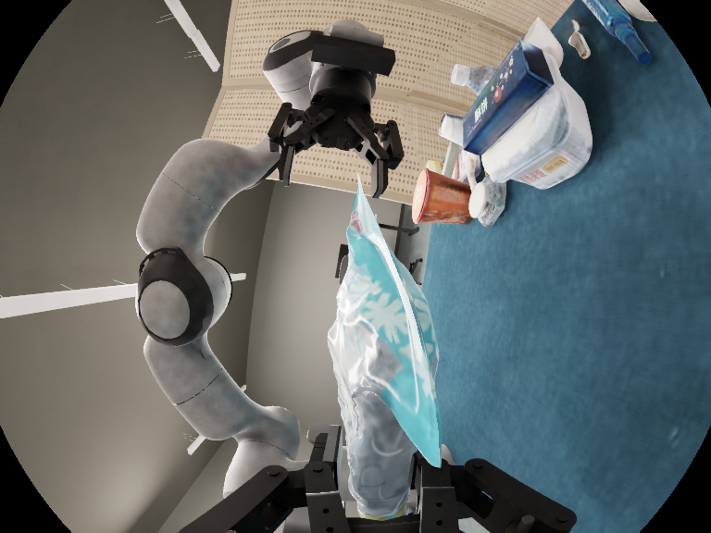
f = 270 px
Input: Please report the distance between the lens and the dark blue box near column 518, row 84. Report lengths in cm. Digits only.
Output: 18.3
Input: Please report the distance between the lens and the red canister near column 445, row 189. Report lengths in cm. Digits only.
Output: 48.6
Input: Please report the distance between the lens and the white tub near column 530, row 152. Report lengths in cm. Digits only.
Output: 22.2
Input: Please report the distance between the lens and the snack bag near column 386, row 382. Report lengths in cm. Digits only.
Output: 7.9
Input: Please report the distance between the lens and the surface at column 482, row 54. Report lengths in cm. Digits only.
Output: 79.8
